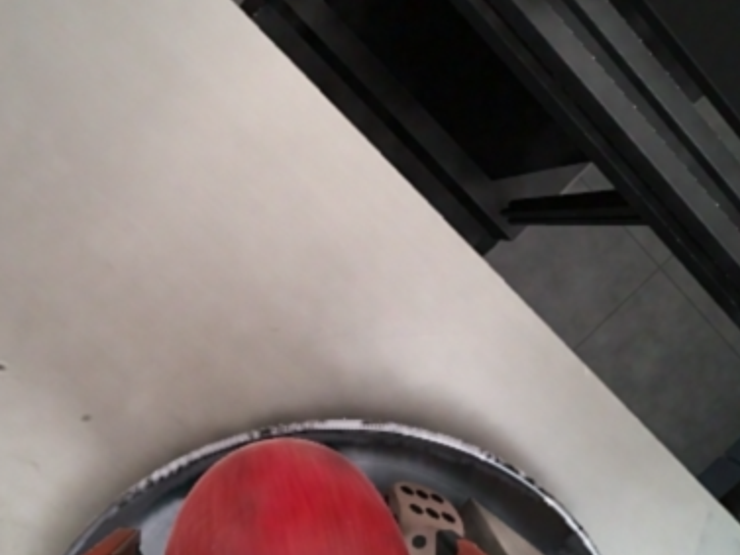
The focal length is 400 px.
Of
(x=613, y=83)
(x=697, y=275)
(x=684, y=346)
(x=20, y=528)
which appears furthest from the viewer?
(x=684, y=346)

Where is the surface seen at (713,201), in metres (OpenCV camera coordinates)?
(0.153, -0.035, 0.225)

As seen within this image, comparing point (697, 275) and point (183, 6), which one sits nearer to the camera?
point (183, 6)

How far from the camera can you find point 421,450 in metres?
0.17

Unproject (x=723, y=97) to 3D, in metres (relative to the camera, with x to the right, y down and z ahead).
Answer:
(0.147, -0.078, 0.211)

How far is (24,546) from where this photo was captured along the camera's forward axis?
143mm

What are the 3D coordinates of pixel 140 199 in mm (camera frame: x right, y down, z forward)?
(-89, -30, 139)

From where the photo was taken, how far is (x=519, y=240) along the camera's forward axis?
101.9 centimetres

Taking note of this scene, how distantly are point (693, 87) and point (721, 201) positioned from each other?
28.6cm

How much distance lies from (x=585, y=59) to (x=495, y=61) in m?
0.31

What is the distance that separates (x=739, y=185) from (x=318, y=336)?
0.21 meters

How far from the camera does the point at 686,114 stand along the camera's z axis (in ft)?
0.71

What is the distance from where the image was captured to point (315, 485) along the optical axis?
115mm

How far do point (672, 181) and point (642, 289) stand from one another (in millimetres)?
1020

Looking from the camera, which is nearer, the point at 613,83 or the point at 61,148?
the point at 61,148

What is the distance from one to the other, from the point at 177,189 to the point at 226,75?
46mm

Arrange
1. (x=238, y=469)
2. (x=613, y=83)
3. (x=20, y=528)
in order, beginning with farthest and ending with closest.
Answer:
(x=613, y=83) → (x=20, y=528) → (x=238, y=469)

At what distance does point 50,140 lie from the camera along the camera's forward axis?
128 millimetres

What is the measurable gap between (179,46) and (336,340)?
0.13 meters

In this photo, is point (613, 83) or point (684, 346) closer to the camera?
point (613, 83)

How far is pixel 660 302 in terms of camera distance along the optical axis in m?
1.13

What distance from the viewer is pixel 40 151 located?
0.13 m

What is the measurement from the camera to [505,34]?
21.0 cm
